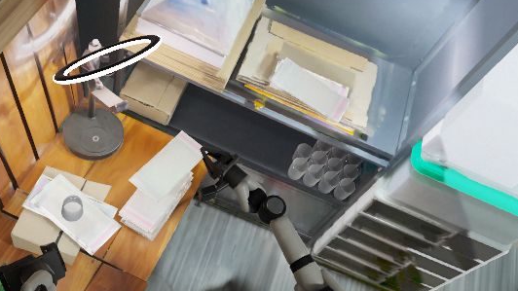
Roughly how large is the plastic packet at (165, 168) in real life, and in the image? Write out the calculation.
Real size ≈ 20.3 cm
Edges: (142, 191), (194, 140)
Size in pixels = sqrt((194 - 142)^2 + (191 - 140)^2) = 73 px
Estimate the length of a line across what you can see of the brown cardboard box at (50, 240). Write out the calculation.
Real size ≈ 16.2 cm
Edges: (14, 224), (77, 253)
Size in pixels = sqrt((77 - 14)^2 + (253 - 224)^2) = 69 px
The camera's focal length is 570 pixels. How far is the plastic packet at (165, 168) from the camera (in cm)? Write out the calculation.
Depth = focal length * real size / size in pixels = 570 * 20.3 / 73 = 158.5 cm
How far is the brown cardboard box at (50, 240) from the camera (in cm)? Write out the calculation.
Depth = focal length * real size / size in pixels = 570 * 16.2 / 69 = 133.8 cm
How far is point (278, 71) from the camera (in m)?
1.457
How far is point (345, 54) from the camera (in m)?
1.571
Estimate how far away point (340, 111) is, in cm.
144.5
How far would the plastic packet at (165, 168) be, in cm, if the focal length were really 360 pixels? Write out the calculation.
Depth = focal length * real size / size in pixels = 360 * 20.3 / 73 = 100.1 cm
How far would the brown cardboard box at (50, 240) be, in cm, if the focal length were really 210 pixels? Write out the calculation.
Depth = focal length * real size / size in pixels = 210 * 16.2 / 69 = 49.3 cm
